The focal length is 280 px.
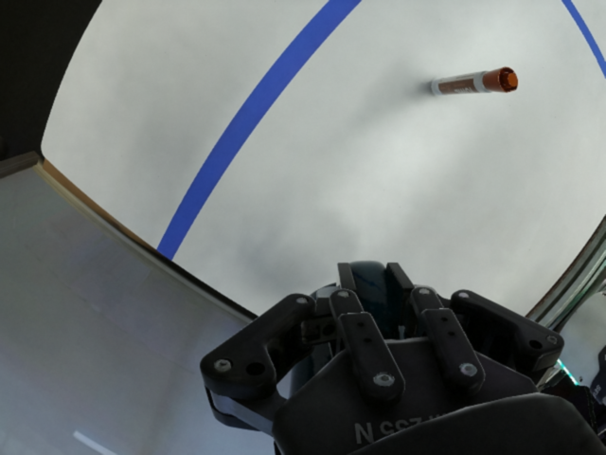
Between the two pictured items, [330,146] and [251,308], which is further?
[251,308]

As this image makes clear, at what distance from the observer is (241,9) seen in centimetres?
21.7

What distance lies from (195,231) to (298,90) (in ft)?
0.62

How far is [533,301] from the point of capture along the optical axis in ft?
1.15

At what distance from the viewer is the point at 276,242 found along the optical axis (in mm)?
312

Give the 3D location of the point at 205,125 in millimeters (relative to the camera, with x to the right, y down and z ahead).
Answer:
(-98, -103, 263)

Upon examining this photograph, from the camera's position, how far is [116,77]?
23.8 cm

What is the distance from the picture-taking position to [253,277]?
33.1cm

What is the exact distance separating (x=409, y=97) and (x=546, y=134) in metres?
0.20

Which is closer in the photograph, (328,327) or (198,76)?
(328,327)

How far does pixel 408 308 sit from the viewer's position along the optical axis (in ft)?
0.41

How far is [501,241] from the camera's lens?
1.014 feet

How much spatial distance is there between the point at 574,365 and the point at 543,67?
44.0 centimetres

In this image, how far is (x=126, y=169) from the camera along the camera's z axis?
28.0 cm

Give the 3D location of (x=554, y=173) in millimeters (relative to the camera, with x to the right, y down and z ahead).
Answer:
(336, -72, 270)

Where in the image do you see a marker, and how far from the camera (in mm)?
[463,85], 184 mm

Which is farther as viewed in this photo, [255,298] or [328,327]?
[255,298]

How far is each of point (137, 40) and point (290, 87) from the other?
181mm
